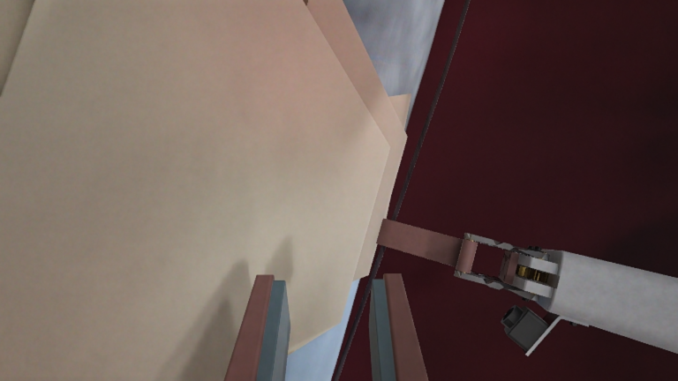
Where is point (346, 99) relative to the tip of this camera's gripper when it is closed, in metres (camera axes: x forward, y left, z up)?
(0.059, -0.006, 0.068)

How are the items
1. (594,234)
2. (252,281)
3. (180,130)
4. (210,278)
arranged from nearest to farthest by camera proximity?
(180,130) < (210,278) < (252,281) < (594,234)

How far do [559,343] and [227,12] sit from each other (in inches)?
23.89

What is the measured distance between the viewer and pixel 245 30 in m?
0.090

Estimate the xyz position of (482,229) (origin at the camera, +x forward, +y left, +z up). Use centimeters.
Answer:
(57.4, -20.2, -5.5)

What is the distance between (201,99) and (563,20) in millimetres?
638

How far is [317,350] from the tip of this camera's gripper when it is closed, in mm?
196

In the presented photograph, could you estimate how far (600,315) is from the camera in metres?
0.246

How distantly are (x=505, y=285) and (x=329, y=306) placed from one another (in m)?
0.137

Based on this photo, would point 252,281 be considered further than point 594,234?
No

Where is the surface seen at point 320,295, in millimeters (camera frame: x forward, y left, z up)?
(201, 9, -52)

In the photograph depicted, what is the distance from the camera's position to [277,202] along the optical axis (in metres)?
0.128

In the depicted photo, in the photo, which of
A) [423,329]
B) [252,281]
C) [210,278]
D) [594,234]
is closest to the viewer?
[210,278]

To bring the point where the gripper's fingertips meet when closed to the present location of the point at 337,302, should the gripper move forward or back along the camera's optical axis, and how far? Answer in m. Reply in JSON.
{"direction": "forward", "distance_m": 0.132}

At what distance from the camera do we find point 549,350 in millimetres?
545

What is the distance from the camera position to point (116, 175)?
0.067m

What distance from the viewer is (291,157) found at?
0.425ft

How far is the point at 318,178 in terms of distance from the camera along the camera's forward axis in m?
0.157

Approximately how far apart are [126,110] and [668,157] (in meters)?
0.639

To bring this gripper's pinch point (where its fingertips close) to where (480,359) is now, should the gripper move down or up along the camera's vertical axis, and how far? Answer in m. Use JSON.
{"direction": "down", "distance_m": 0.204}

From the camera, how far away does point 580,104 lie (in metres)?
0.560

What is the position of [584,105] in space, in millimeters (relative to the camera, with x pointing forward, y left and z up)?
(558, -337, 117)

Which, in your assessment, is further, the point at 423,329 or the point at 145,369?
the point at 423,329

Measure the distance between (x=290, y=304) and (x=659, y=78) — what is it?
60.9cm

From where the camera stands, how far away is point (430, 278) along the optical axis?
584mm

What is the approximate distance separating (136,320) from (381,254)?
315mm

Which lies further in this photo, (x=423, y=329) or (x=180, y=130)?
(x=423, y=329)
